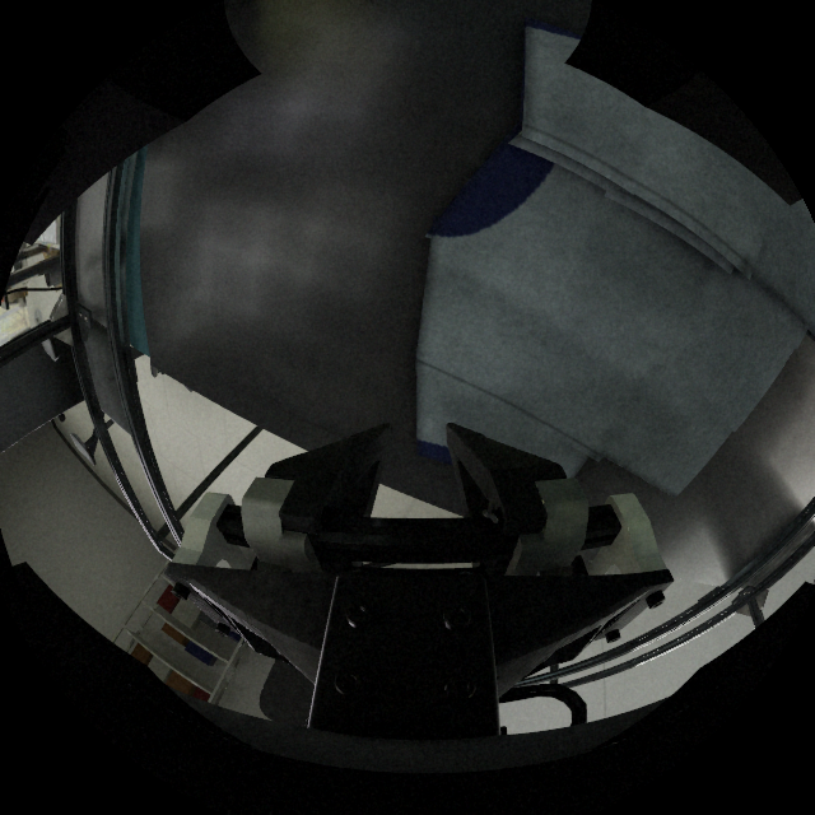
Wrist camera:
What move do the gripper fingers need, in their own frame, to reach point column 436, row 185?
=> right by 7 millimeters / up by 125 millimeters / forward by 26 millimeters
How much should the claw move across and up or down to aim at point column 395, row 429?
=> left by 16 millimeters / down by 23 millimeters
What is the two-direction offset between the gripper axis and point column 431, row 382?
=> right by 6 millimeters / up by 17 millimeters
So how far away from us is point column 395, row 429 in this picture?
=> 205 millimeters
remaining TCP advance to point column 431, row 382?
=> 22 millimeters
